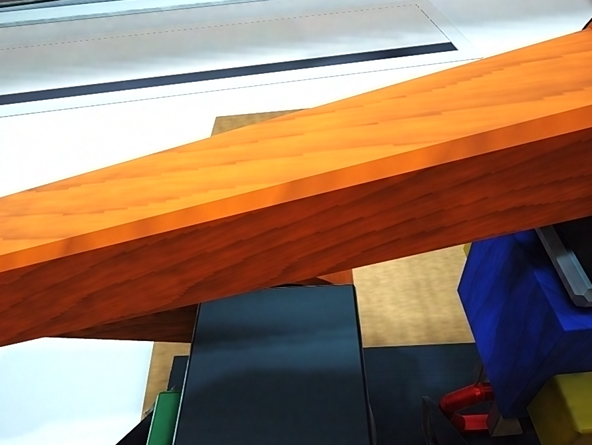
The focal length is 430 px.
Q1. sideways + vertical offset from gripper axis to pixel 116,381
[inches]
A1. Left by 2.7 inches; down by 1.0 inches.

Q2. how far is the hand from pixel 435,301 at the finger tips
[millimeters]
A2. 78 millimeters.

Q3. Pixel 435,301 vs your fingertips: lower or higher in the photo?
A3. Higher.

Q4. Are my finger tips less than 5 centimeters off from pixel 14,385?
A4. No.

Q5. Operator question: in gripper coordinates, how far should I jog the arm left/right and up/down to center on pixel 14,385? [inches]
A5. Left by 4.0 inches; down by 1.1 inches.

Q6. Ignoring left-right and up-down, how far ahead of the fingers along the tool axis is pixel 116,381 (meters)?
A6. 0.034 meters.

